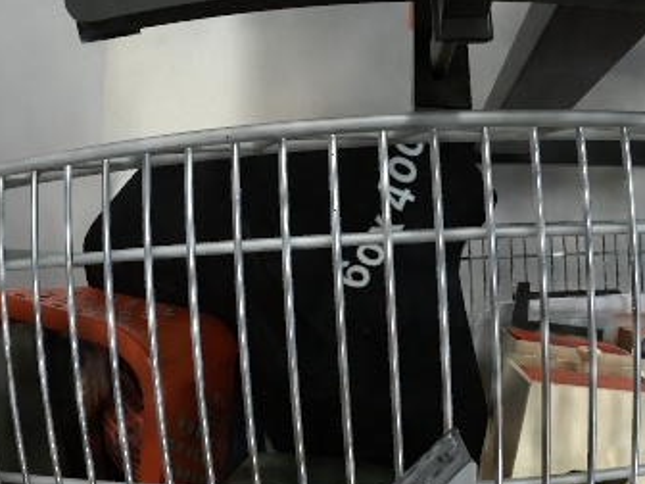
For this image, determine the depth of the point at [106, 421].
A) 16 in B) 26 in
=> A
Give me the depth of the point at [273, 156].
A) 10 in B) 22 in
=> B
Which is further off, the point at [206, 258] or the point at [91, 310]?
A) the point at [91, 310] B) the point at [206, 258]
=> B
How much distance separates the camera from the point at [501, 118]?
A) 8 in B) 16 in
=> A
